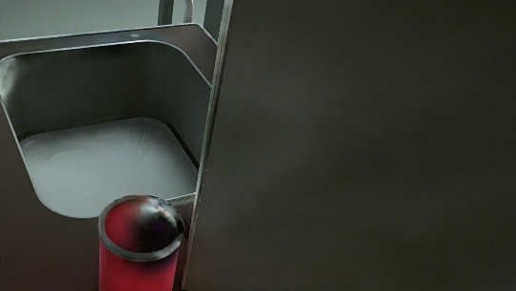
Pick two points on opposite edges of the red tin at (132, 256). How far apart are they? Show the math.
Real span ≈ 7.8 cm
Opposite edges: (99, 258), (177, 255)
Span in pixels = √((177 − 99)² + (258 − 255)²) = 78 px
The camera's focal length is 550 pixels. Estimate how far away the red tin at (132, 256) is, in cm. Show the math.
Distance from the camera = focal length × real span ÷ span in pixels = 550 × 7.8 ÷ 78 = 55.0 cm
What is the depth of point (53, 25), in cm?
272.1
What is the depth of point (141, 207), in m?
0.560
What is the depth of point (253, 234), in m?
0.545
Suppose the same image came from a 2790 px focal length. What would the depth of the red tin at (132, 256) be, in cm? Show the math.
Distance from the camera = focal length × real span ÷ span in pixels = 2790 × 7.8 ÷ 78 = 279.0 cm
